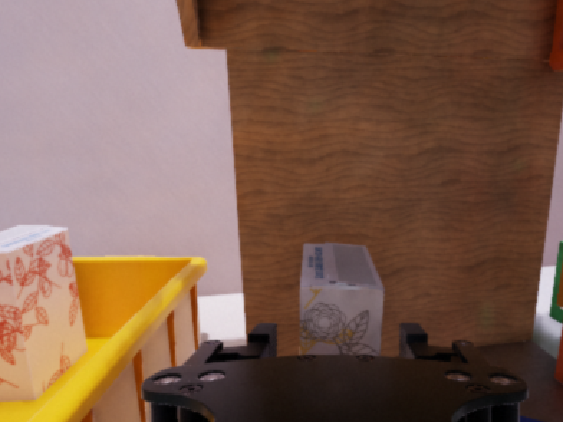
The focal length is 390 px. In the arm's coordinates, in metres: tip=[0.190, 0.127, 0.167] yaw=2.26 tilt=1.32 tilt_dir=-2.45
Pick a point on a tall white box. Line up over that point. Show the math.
Tall white box: at (331, 273)
Going straight down, the gripper lands: below the image
Error right in the image: about -0.003 m
Error up in the image: about 0.015 m
Image right, in the arm's axes = (cos(yaw), sin(yaw)) = (cos(2.26), sin(2.26)) = (-0.636, 0.772)
Image up, in the arm's axes = (-sin(yaw), cos(yaw)) = (-0.772, -0.636)
Move = error right * image right + error up * image up = -0.003 * (-0.636, 0.772) + 0.015 * (-0.772, -0.636) = (-0.010, -0.012) m
Target = tip + move = (0.190, 0.127) + (-0.010, -0.012) = (0.180, 0.115) m
Length of the move = sqrt((-0.010)^2 + (-0.012)^2) = 0.016 m
Lined up to begin with (within 0.02 m)? 0.016 < 0.02, so yes
